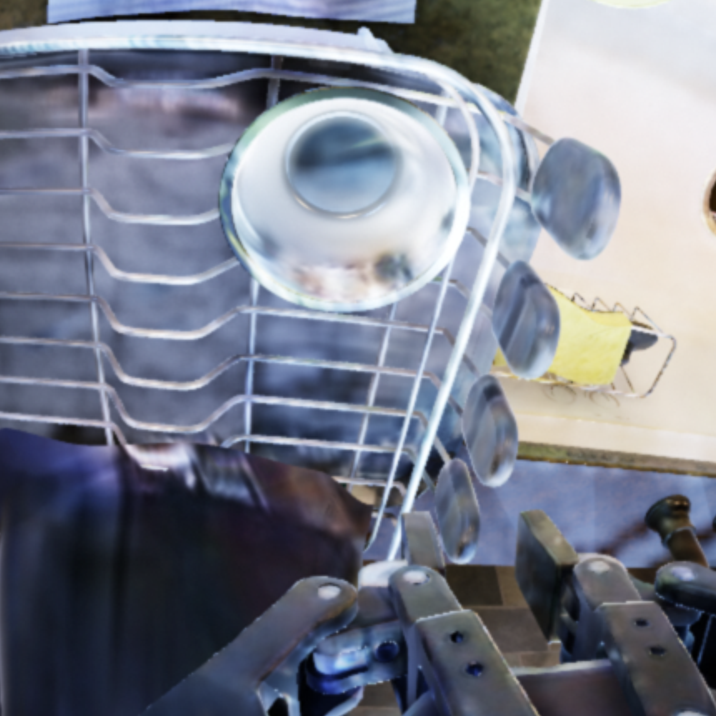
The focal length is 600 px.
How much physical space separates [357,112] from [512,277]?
0.100m

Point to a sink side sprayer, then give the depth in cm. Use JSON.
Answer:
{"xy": [675, 513], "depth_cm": 48.2}

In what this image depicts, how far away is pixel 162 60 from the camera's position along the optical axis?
0.266 m

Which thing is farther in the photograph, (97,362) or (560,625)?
(97,362)

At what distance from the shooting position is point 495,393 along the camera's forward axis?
0.273 m

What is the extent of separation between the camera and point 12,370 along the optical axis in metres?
0.362

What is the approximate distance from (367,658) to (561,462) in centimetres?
38.6

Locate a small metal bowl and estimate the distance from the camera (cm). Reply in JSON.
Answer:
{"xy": [343, 185], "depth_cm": 27.4}

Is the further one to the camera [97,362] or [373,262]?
[97,362]

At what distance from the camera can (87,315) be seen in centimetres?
34.4

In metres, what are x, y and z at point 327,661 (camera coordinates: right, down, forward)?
(-0.006, 0.060, 0.108)

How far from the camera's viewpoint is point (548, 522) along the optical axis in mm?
152

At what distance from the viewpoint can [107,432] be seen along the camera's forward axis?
359mm

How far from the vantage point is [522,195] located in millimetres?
248

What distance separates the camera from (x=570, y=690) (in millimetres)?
80

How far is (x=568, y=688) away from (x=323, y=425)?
32.9cm

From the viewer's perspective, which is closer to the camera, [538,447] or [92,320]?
[92,320]

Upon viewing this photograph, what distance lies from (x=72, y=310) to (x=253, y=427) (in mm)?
145

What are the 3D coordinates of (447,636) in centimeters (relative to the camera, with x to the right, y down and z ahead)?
(1.4, 4.4, 8.7)
